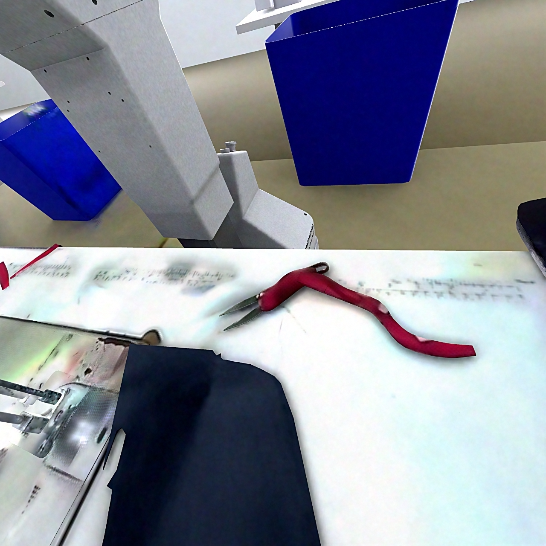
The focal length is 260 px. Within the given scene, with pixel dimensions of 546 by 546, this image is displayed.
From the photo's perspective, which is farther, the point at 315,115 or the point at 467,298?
the point at 315,115

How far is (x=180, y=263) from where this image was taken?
0.387m

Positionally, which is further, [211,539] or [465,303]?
[465,303]

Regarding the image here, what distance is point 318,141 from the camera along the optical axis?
4.698 feet

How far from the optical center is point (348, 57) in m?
1.099

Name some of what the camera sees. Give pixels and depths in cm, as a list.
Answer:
- thread snips (289, 286): 29.8 cm
- red ribbon (414, 345): 23.5 cm

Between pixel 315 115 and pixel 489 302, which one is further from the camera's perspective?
pixel 315 115

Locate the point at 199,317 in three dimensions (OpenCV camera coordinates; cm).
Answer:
(-9.0, 5.4, 31.8)

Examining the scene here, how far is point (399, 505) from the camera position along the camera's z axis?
180mm

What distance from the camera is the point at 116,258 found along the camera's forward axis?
0.431 meters

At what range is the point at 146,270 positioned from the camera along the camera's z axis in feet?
1.295

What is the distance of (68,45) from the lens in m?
0.364

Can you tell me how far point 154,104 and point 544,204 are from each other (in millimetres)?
565

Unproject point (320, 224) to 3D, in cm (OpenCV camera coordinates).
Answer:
(26.8, -27.0, 144.9)

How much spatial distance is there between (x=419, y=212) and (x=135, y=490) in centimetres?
149.9

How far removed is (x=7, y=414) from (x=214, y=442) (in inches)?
7.96

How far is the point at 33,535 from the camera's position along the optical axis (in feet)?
0.720

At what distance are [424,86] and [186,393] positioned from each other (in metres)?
1.453
